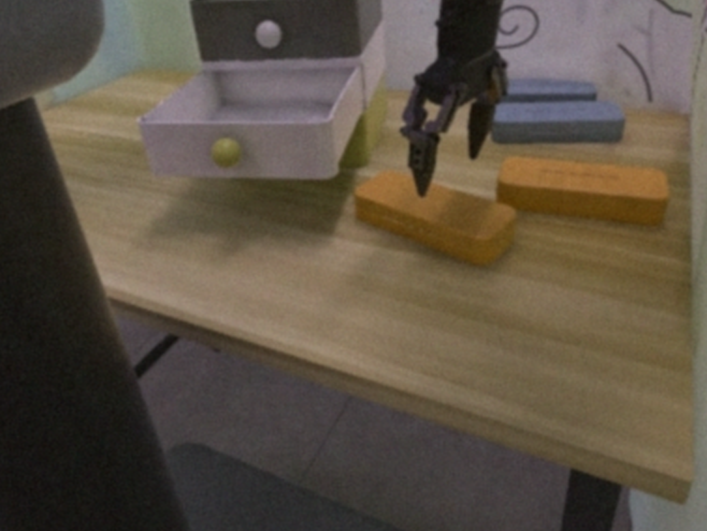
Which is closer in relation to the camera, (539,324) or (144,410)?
(144,410)

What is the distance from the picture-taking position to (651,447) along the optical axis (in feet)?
1.26

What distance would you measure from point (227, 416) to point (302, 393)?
6.99 inches

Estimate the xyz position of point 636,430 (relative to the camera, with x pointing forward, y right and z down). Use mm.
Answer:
(394, 185, 106)

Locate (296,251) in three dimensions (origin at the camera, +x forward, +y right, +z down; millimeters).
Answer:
(590, -57, -16)

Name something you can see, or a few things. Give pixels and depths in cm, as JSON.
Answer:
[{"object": "orange glasses case", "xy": [479, 234], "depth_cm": 53.0}, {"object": "blue glasses case", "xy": [586, 120], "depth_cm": 71.7}]

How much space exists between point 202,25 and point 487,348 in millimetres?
482

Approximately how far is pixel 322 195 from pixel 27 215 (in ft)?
1.33

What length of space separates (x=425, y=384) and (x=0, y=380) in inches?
10.65

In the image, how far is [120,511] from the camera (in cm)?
42.4

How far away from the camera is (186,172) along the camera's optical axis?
58.5 cm

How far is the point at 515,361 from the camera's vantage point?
1.476 feet

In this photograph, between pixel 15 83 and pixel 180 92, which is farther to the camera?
pixel 180 92

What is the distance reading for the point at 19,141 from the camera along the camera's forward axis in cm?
29.0

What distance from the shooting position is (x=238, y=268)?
57.5 cm

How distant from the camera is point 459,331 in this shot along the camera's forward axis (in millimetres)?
480

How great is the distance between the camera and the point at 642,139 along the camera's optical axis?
2.405 feet

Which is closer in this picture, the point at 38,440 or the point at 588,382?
the point at 38,440
